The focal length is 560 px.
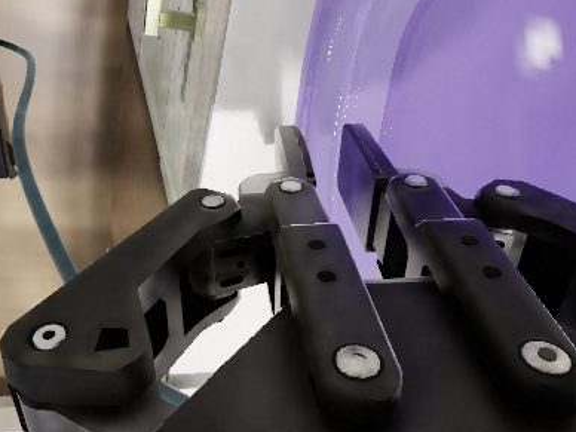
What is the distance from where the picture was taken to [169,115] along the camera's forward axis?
38.7 centimetres

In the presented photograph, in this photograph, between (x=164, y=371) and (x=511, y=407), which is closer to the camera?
(x=511, y=407)

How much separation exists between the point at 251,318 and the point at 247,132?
0.08 meters

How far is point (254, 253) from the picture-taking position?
12.3 cm

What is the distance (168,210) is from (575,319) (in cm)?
8.6

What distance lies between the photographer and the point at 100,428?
0.08m

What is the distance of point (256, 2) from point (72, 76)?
0.96 metres

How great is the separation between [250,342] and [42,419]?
0.112ft

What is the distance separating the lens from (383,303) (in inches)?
3.84

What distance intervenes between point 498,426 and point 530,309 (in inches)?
0.75

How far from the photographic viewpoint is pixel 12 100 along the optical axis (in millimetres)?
1004

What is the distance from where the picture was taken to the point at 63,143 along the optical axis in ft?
3.53

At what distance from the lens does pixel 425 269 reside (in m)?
0.11

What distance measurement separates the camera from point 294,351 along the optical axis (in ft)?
0.28

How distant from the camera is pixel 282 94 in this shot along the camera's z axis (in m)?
0.18

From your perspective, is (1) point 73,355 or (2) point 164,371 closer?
(1) point 73,355

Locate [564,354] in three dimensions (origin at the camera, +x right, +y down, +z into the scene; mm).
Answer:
(36, 18, 79)

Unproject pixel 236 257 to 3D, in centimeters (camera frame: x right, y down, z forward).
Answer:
(-1.1, 0.9, 12.1)

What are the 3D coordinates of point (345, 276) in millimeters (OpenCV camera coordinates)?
(9, 10, 91)

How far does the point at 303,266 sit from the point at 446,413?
1.19 inches
